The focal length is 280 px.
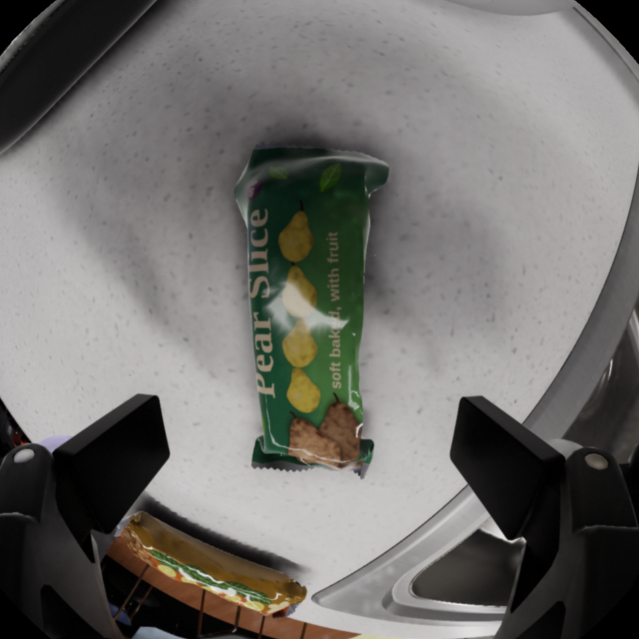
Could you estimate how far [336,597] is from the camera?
0.422 feet

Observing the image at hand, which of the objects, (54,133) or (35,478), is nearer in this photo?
(35,478)

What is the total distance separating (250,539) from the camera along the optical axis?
12.5 centimetres

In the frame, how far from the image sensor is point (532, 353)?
112mm

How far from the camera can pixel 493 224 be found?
0.340 feet

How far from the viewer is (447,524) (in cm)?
11.9

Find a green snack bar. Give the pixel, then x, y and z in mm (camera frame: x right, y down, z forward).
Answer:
(306,253), at (-4, -19, 80)

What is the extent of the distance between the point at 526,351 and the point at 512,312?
2.2 centimetres

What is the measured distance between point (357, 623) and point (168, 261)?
30.6 cm

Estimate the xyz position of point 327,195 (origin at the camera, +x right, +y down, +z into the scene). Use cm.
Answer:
(0.2, -3.7, 7.8)

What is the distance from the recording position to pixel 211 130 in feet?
0.32

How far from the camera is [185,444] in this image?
11.6 centimetres

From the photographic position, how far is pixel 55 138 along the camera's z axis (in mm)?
93

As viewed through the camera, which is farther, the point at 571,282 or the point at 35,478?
the point at 571,282

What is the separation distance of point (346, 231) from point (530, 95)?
151 millimetres

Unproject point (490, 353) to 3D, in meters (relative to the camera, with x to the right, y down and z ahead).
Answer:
(0.077, 0.015, 0.111)

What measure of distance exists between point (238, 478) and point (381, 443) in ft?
0.23

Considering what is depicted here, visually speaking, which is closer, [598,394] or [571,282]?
[571,282]
